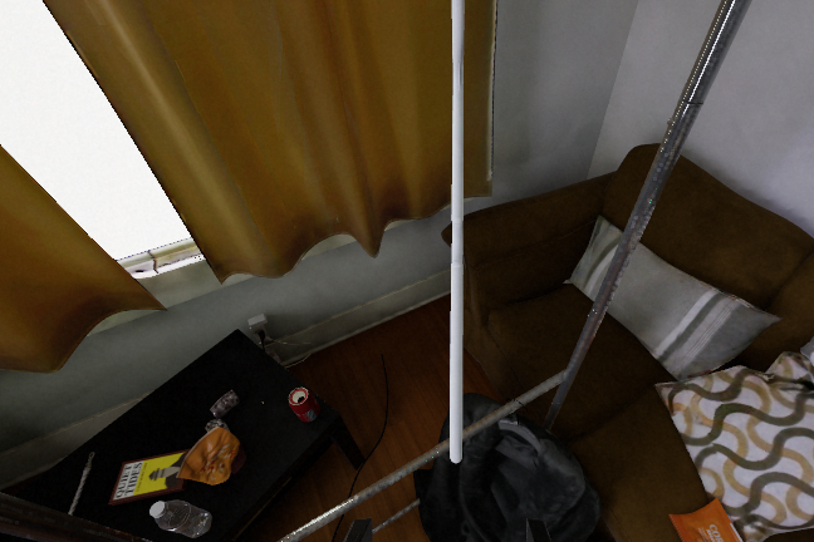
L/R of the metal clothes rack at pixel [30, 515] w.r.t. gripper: left
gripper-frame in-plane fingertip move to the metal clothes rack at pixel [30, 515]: left 36.4 centimetres, down 9.3 centimetres
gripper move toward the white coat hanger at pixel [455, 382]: right 0.1 centimetres, up 5.0 centimetres, forward 4.6 centimetres
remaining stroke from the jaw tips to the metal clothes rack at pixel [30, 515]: 18.2 centimetres
